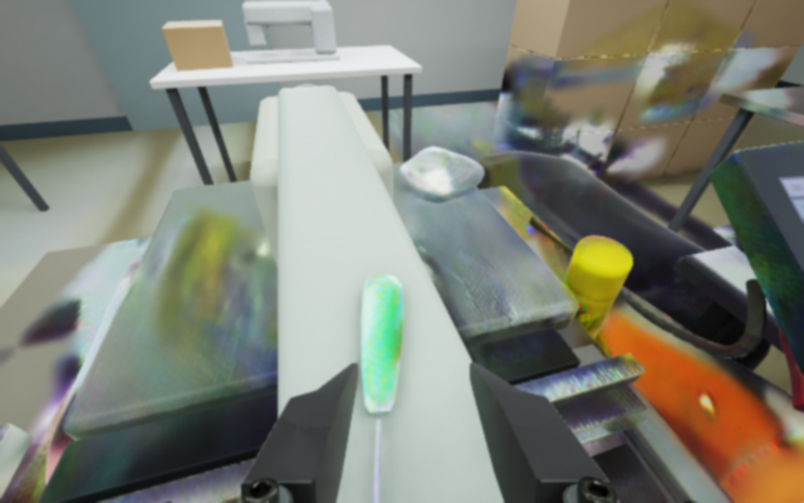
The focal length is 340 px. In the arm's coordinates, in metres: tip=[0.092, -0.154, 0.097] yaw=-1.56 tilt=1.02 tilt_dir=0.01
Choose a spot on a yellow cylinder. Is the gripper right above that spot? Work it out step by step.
Yellow cylinder: at (593, 265)
Where the gripper would land: (411, 411)
Error right in the picture: about 0.244 m
Error up in the picture: about 0.260 m
Picture right, in the arm's axes = (cos(yaw), sin(yaw)) = (cos(-1.56), sin(-1.56)) = (0.011, -1.000)
Picture up, in the arm's axes = (-sin(yaw), cos(yaw)) = (1.000, 0.011)
Move = error right * picture right + error up * picture up = 0.244 * (0.011, -1.000) + 0.260 * (1.000, 0.011) = (0.263, -0.241) m
Goal = tip + move = (0.092, -0.154) + (0.263, -0.241) = (0.355, -0.395) m
Distance to move = sqrt(0.263^2 + (-0.241)^2) = 0.357 m
Lined up (within 0.02 m)? 0.357 >= 0.02, so no
